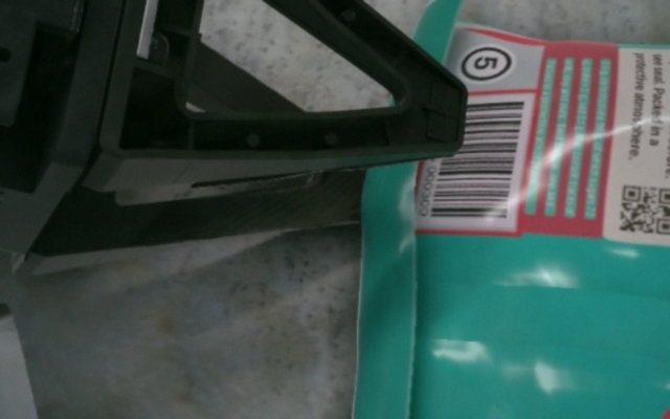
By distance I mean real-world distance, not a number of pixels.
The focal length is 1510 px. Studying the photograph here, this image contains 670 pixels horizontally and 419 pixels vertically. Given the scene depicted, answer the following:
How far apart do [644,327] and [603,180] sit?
1.33 inches

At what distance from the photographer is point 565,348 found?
31.1 centimetres

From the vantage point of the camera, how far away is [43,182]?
26.4 cm

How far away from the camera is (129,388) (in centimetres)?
34.2

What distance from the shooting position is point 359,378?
0.315 meters

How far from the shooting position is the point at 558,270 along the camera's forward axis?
1.042ft

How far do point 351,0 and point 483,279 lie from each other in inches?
2.68

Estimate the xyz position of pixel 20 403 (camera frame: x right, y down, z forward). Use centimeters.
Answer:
(-5.6, 3.4, 26.8)

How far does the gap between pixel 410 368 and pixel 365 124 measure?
0.053m

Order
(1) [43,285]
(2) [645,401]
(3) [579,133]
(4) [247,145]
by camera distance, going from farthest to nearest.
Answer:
(1) [43,285]
(3) [579,133]
(2) [645,401]
(4) [247,145]

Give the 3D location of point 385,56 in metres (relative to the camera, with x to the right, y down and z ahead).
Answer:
(0.010, -0.030, 0.299)

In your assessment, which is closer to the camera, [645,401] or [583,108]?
[645,401]

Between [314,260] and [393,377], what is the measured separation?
46 mm

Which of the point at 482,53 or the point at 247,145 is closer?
the point at 247,145

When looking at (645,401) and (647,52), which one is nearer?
(645,401)

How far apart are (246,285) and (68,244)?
0.155ft

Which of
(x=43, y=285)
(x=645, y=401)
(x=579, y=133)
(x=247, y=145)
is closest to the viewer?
(x=247, y=145)

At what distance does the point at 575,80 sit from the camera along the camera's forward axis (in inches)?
13.21

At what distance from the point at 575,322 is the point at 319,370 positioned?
62 mm

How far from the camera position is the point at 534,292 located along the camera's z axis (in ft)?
1.036

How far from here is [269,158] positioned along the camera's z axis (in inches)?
10.76

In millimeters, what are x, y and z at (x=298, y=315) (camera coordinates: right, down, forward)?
(-8, 24, 344)

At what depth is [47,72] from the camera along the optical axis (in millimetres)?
268
